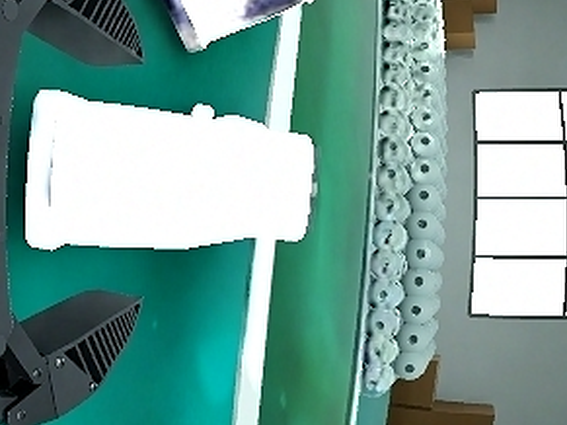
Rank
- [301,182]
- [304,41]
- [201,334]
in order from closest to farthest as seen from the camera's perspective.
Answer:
[301,182]
[201,334]
[304,41]

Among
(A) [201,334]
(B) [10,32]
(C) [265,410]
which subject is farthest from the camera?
(C) [265,410]

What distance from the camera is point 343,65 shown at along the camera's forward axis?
683 mm

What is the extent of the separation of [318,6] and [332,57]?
0.090 meters

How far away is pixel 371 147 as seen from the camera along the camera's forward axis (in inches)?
33.34

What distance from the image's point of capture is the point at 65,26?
0.113 meters

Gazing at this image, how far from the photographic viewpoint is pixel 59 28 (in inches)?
4.47

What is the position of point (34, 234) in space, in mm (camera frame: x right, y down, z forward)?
(-123, 14, 176)

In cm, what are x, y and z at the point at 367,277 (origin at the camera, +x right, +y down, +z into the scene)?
(17.2, 13.7, 82.7)

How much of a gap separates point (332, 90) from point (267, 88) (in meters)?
0.216

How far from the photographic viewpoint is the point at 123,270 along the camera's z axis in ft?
0.910

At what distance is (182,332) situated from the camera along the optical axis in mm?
336

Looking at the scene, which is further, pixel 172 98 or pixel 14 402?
pixel 172 98

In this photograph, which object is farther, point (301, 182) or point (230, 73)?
point (230, 73)

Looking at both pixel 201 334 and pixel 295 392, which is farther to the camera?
pixel 295 392

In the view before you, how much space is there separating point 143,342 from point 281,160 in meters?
0.187

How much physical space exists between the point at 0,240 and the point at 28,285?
168 mm

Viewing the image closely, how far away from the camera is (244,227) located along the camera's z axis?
20.3 cm

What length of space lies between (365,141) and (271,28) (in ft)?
1.355

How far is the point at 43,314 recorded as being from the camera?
0.129 metres

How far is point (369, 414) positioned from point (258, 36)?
3.069ft

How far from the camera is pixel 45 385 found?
9.8 centimetres

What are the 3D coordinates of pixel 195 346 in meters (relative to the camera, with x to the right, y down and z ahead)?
(-0.080, 0.122, 0.353)
